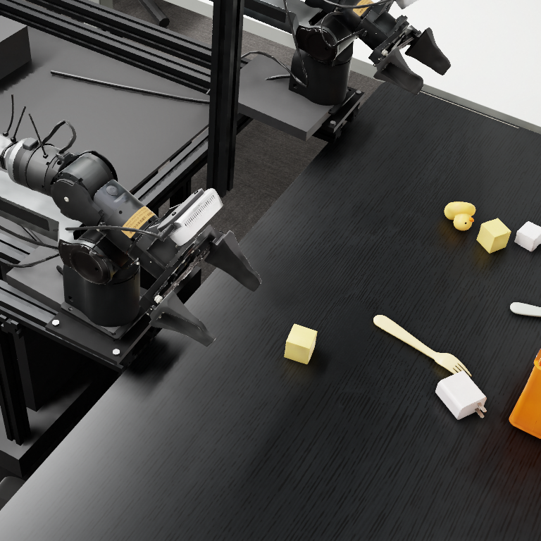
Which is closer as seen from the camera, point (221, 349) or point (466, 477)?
point (466, 477)

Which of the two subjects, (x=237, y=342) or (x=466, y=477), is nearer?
(x=466, y=477)

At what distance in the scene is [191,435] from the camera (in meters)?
1.209

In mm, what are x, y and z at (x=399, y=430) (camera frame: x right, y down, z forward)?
(167, 207, 1238)

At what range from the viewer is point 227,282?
139.9cm

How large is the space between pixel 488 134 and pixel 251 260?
54.0 centimetres

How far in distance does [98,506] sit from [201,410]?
0.185m

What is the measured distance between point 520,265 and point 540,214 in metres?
0.133

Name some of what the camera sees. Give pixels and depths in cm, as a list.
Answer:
- yellow cube (304, 349): 128.1 cm
- yellow rubber duck (455, 208): 150.1 cm
- white charger (457, 387): 125.9 cm
- knife (517, 308): 139.5 cm
- yellow fork (399, 331): 134.8 cm
- white cube (530, 239): 147.8 cm

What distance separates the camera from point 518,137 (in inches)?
66.86

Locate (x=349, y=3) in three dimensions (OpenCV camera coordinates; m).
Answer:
(0.121, -0.408, 1.465)

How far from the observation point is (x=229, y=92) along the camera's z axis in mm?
1363

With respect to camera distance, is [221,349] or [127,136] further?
[127,136]

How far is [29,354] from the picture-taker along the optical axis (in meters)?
1.679

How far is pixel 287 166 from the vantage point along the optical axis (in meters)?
2.739

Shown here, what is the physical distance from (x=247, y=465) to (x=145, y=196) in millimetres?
505

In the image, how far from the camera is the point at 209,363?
1.292 meters

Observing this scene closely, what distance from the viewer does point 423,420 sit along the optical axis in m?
1.251
